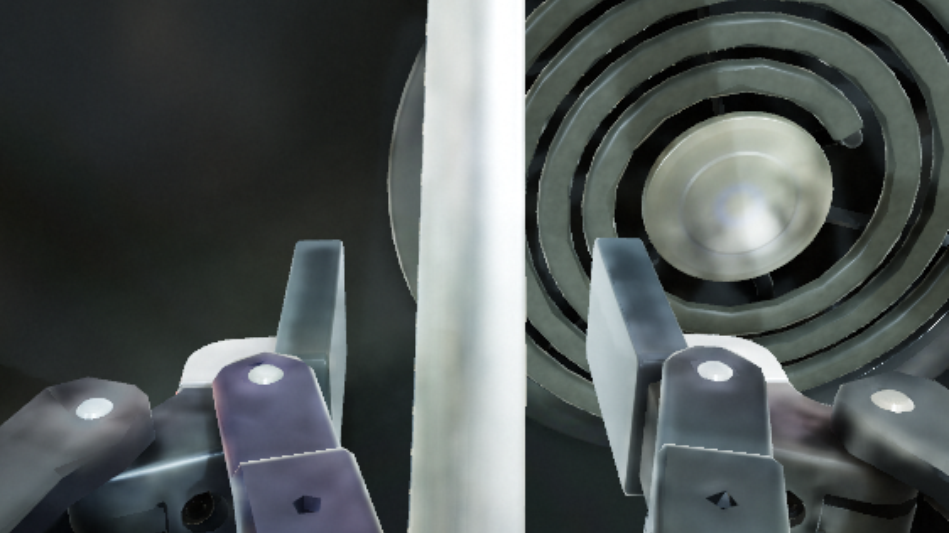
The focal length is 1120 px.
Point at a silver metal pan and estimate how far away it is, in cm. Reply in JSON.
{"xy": [475, 439], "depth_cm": 23.8}
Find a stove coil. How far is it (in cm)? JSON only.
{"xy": [764, 166], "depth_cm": 28.2}
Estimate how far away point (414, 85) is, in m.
0.28
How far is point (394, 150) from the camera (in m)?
0.29
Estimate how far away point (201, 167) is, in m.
0.30
